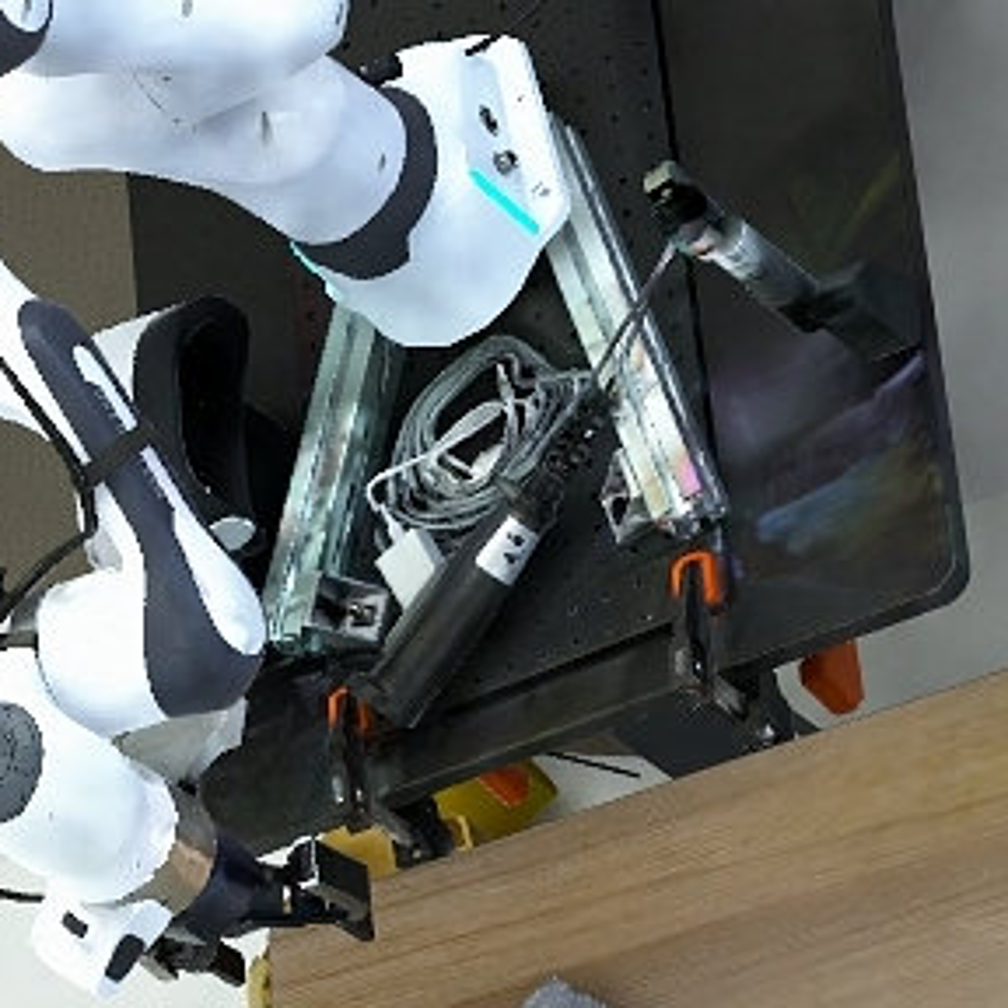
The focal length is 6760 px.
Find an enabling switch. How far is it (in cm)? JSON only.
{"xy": [512, 523], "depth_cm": 440.7}
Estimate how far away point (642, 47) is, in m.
4.554
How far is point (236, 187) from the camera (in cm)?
432.6
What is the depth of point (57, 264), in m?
5.812
